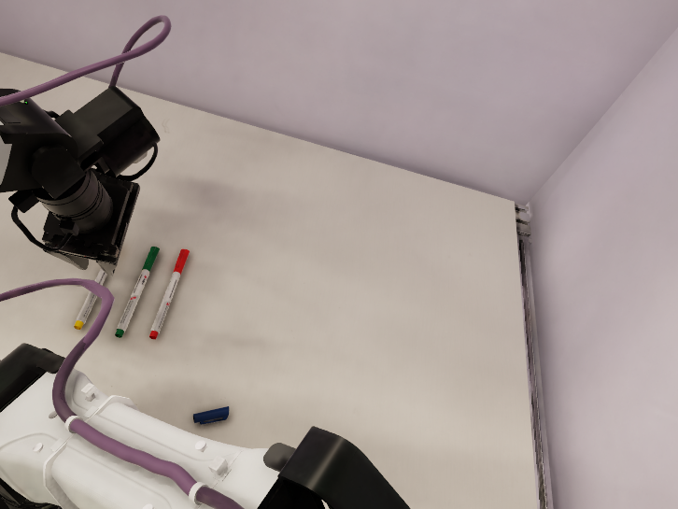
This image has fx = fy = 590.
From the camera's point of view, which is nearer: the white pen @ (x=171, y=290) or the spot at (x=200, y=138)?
Going with the white pen @ (x=171, y=290).
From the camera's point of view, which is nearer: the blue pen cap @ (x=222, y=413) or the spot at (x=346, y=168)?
Going with the blue pen cap @ (x=222, y=413).
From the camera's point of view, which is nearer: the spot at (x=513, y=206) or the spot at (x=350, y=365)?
Going with the spot at (x=350, y=365).
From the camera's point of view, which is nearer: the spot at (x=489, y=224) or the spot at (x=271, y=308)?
Going with the spot at (x=271, y=308).
